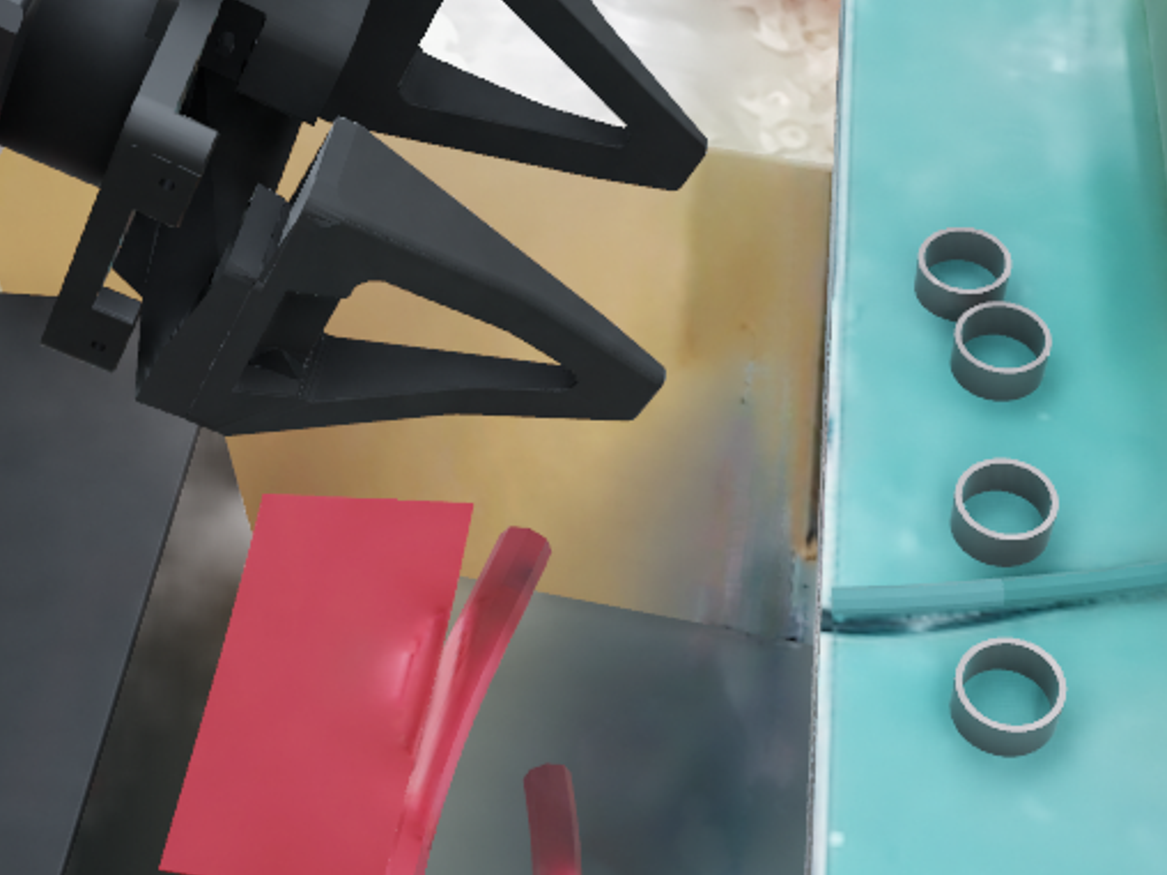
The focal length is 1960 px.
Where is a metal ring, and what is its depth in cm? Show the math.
Location: (949, 242)
Edges: (914, 274), (1010, 274)
Size in pixels = 1010 − 914 = 96 px
Actual size ≈ 2.2 cm
Depth = focal length × actual size / size in pixels = 1960 × 2.2 / 96 = 44.9 cm
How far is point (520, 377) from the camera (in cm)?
35.2
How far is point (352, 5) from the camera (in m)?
0.325
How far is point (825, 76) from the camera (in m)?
1.269
